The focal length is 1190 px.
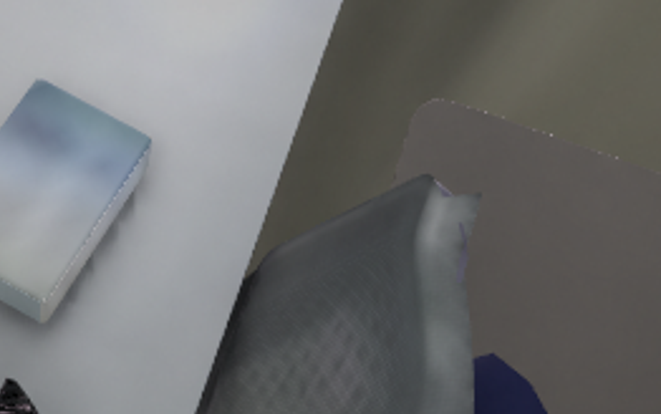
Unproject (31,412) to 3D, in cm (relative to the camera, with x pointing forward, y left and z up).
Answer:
(54.9, 14.2, -9.8)

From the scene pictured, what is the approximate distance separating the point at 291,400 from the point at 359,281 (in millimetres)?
73

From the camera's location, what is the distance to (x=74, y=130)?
2.235 ft

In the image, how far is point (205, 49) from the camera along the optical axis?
0.77 meters

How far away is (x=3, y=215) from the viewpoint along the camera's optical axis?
64.7cm

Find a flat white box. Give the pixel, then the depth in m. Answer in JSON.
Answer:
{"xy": [1, 223], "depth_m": 0.644}

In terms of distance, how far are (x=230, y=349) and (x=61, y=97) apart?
0.586ft

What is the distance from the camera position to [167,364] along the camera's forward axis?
0.66 meters

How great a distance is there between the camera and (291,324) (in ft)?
2.08

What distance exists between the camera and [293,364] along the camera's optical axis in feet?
2.03

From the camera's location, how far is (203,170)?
28.61 inches

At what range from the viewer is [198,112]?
745 millimetres

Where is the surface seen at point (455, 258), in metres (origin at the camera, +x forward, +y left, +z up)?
(0.557, -0.057, -0.024)
